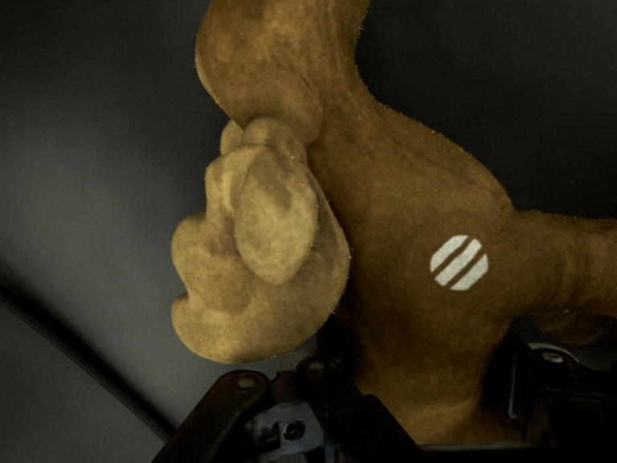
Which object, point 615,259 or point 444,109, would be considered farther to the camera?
point 444,109

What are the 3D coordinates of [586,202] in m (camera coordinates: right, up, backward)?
(0.115, 0.012, -0.190)

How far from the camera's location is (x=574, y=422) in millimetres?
90

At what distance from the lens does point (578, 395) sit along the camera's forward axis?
9.8 centimetres

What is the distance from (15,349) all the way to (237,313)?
0.499 ft

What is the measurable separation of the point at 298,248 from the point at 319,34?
0.053 m

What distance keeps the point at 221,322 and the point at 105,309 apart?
0.356 feet

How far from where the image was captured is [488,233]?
120 millimetres

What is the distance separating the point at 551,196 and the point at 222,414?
15.7 centimetres

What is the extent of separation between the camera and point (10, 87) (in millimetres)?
173

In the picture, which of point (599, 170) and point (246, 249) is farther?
point (599, 170)

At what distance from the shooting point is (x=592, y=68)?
0.173 metres

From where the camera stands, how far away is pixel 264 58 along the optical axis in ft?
0.347

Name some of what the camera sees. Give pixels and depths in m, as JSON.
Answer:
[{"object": "black cable", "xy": [96, 373], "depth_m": 0.205}]

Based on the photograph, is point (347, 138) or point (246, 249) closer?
point (246, 249)

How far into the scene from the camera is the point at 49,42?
168 millimetres

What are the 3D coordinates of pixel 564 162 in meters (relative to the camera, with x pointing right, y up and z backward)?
(0.103, 0.028, -0.185)

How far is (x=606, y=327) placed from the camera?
162mm
